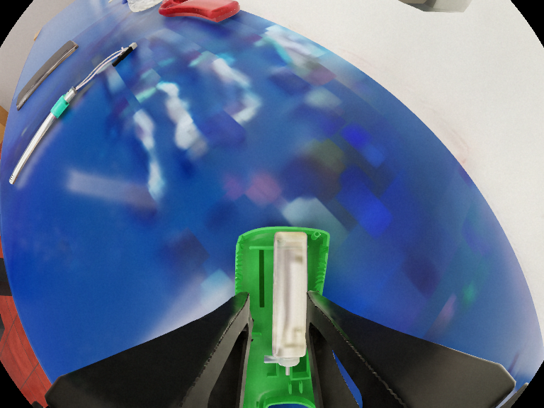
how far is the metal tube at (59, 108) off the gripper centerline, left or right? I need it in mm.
Close to 228 mm to the left.
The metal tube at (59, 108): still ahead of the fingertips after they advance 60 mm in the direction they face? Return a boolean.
true
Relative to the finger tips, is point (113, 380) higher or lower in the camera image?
Point (113, 380) is lower in the camera image.
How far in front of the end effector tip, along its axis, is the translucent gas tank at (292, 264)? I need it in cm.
Close to 0.6 cm.
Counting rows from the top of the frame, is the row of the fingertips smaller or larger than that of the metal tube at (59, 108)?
The row number is larger for the fingertips.
